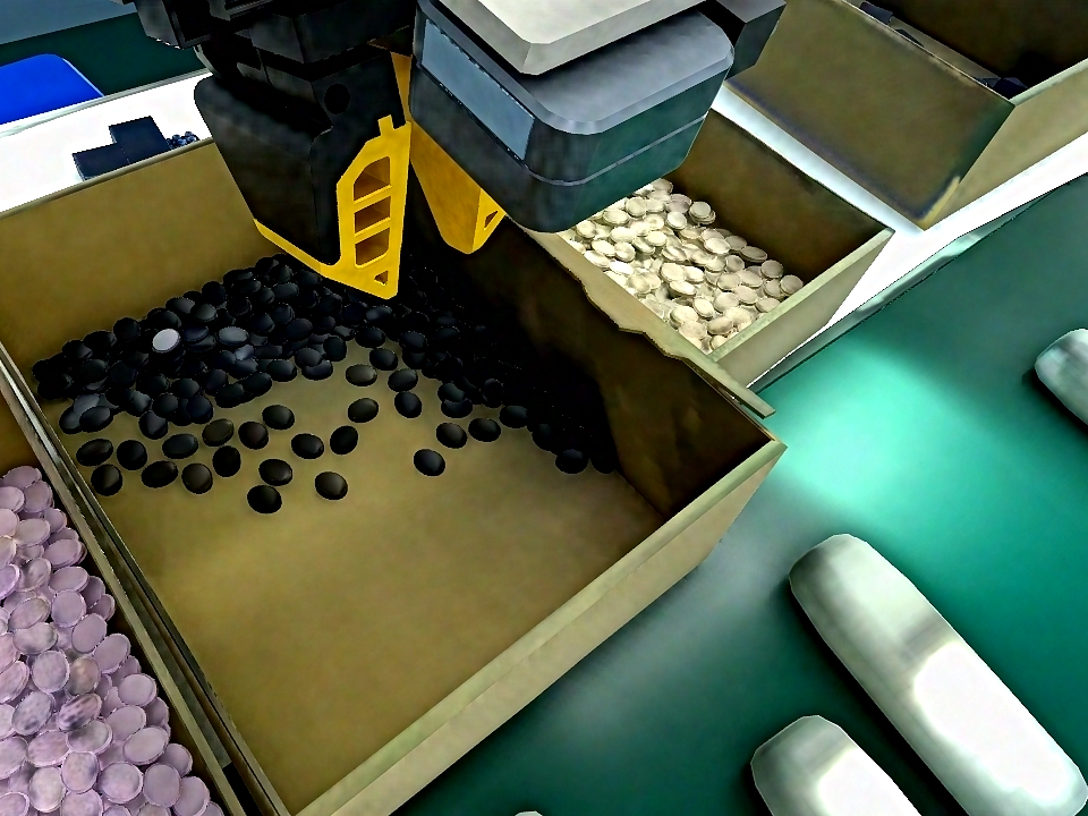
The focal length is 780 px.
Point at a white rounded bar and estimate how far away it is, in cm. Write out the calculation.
Location: (893, 632)
Edges: (893, 725), (975, 652)
Size in the image = √((975 − 893)² + (725 − 652)²) = 110 px
Physical size ≈ 3.5 cm
Depth = focal length × physical size / size in the image = 780 × 3.5 / 110 = 24.8 cm
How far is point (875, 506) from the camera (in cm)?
31.6
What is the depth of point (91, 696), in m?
0.23
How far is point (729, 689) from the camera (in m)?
0.27
